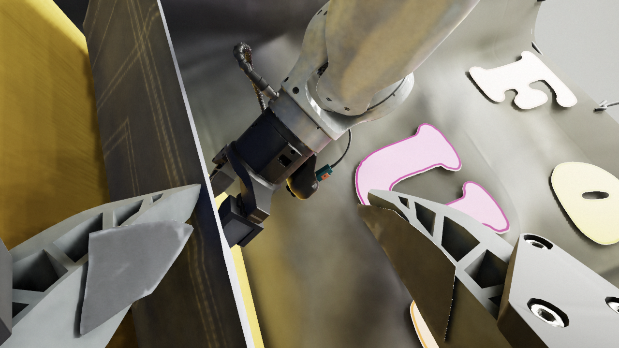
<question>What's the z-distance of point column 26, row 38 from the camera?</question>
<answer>approximately 18.8 centimeters</answer>
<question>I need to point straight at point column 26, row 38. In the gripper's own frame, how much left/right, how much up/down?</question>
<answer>left: 19.4 centimeters and up: 7.7 centimeters</answer>
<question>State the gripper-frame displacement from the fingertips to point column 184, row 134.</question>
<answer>left: 4.9 centimeters, up: 2.9 centimeters and forward: 2.0 centimeters</answer>
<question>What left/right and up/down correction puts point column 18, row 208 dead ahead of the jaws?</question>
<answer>left: 15.1 centimeters and down: 1.4 centimeters</answer>
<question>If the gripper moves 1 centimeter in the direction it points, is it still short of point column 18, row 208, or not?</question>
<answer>yes</answer>
